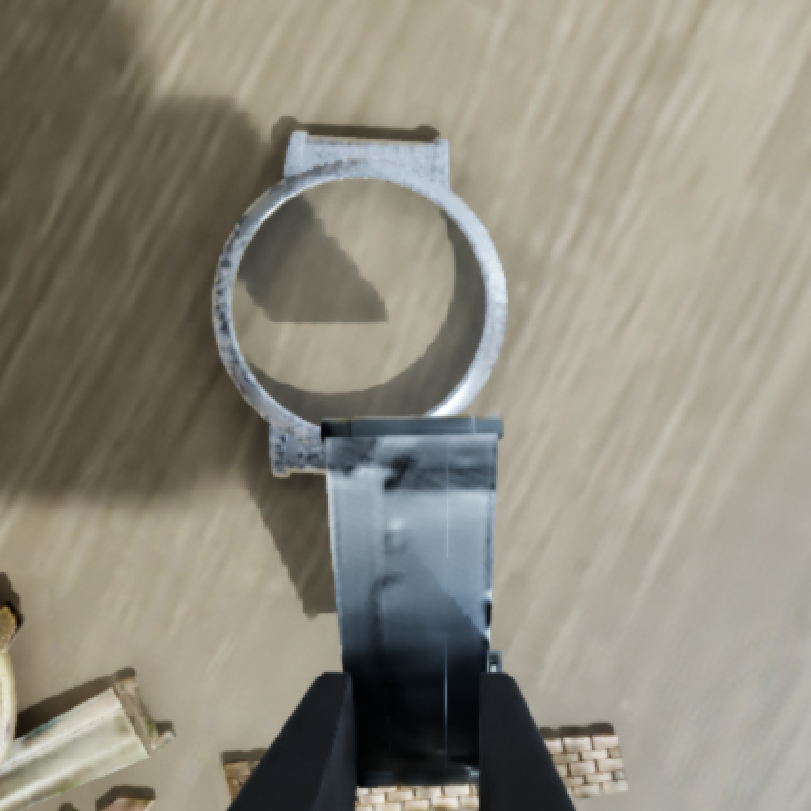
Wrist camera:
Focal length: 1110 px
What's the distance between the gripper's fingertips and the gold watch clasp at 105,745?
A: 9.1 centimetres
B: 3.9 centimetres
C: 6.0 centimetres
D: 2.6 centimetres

A: 9.1 centimetres

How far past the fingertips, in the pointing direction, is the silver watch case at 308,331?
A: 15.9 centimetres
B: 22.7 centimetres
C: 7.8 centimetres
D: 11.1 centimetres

C: 7.8 centimetres

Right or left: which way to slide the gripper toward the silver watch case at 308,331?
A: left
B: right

A: left

